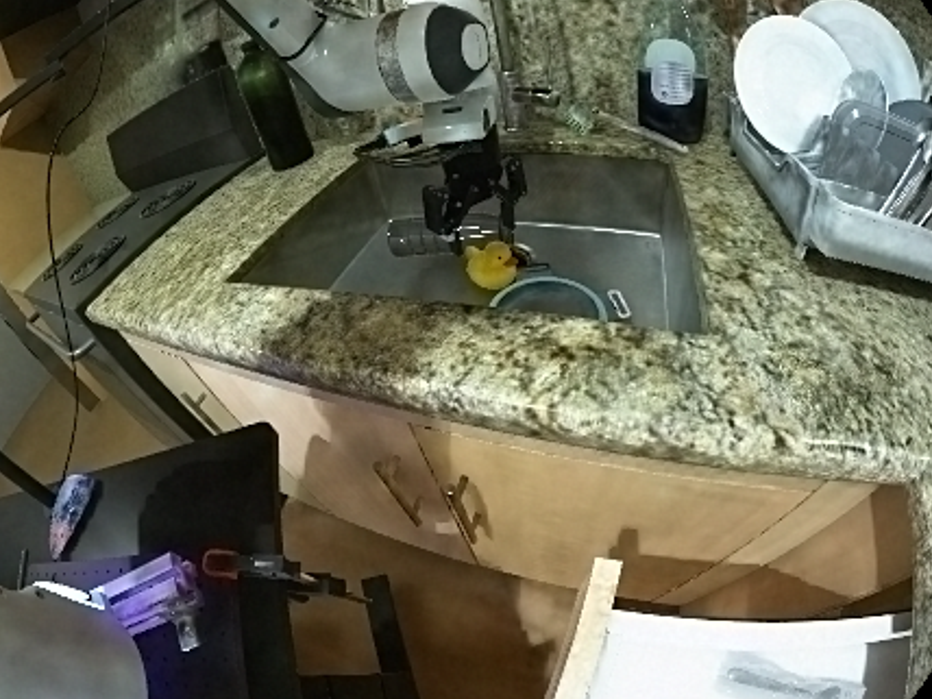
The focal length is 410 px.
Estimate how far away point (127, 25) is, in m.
0.677
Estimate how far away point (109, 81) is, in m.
0.854
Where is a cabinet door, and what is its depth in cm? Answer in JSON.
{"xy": [351, 449], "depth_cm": 52.7}
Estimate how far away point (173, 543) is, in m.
0.343
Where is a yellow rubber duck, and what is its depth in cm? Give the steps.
Position in the image: (497, 273)
Edge pixels: (492, 242), (492, 289)
Size in the image = 289 - 242 = 47 px
Physical size ≈ 6.7 cm
Distance = focal length * physical size / size in the image = 410 * 6.7 / 47 = 58.4 cm
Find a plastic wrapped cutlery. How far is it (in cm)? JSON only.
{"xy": [750, 676], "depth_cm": 16.9}
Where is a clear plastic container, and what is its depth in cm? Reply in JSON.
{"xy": [859, 153], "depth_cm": 19.4}
